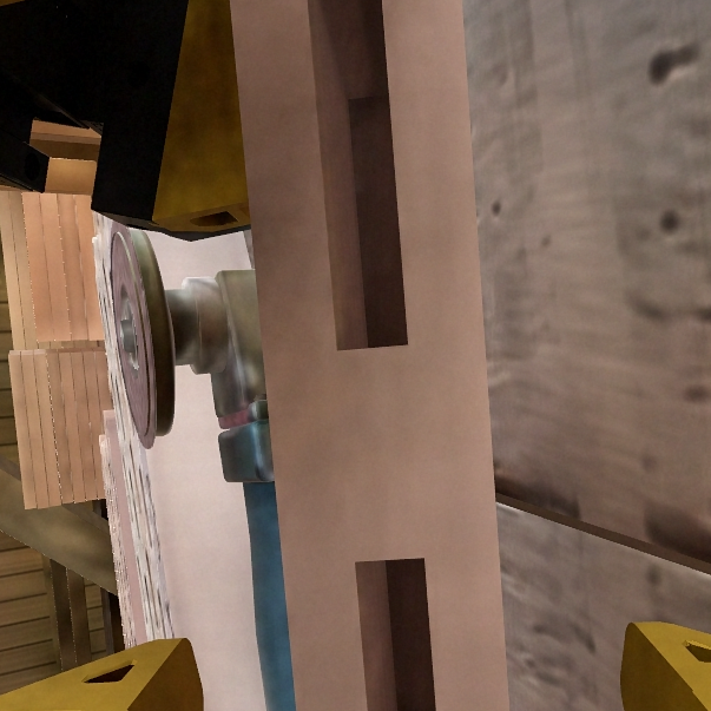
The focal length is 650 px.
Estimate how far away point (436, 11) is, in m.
0.064
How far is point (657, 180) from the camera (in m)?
0.143
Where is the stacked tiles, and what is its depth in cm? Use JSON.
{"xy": [80, 433], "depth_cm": 138.0}
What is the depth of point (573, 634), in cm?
18.1
